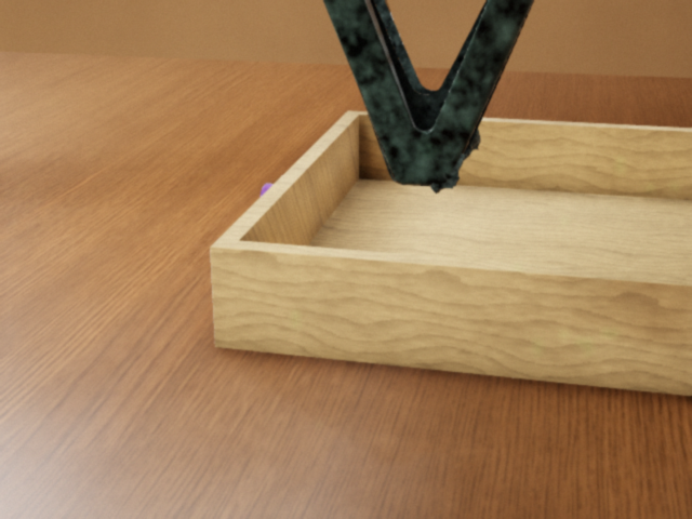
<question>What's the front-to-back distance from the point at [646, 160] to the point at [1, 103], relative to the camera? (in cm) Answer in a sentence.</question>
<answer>Along the optical axis, the point at [1, 103] is offset behind the point at [646, 160] by 23.2 cm.</answer>
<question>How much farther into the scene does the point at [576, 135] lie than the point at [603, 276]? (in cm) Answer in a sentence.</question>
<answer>How much farther the point at [576, 135] is than the point at [603, 276] from the camera: 18.8 cm.</answer>
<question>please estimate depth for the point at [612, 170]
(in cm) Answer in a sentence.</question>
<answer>From the viewpoint of this photo, the point at [612, 170] is 52.7 cm away.</answer>
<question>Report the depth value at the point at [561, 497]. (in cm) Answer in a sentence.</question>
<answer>Measured from the camera, the point at [561, 497] is 29.0 cm away.</answer>
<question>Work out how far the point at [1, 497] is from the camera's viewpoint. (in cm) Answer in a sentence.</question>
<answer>In camera coordinates, the point at [1, 497] has a depth of 29.1 cm.</answer>
